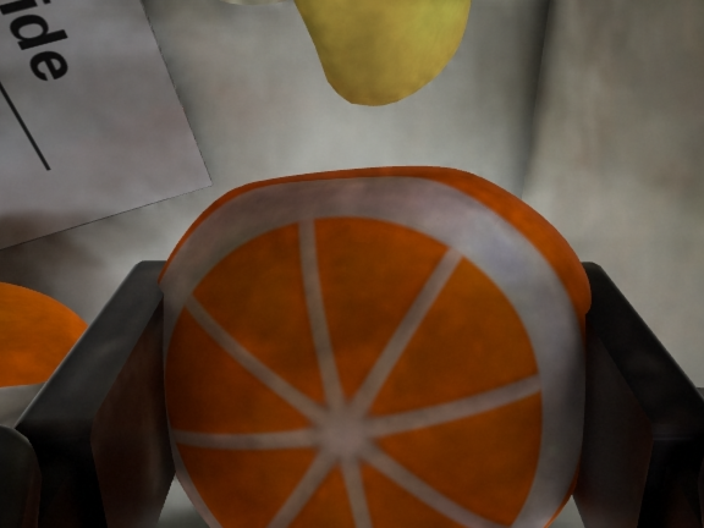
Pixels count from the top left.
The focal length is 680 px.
- Work out how much farther the spot at pixel (369, 111) lies from the camera than the orange half plush near (273, 394) does. Tell me briefly.
- Estimated 9.8 centimeters.
- Tell me how far it is between the spot at pixel (25, 143) and the orange half plush near (273, 394). Tell me briefly.
- About 10.5 centimeters, straight-line.
- Quick one: depth of the spot at pixel (26, 32)? Tell me briefly.
- Maybe 13.3 centimeters.
- Along the viewing direction, how far away is the spot at pixel (25, 143)? Answer in a sentence.
- The depth is 14.7 centimeters.
- Quick sanity check: the spot at pixel (97, 16) more than 20 centimeters out from the camera? Reply YES or NO.
- NO
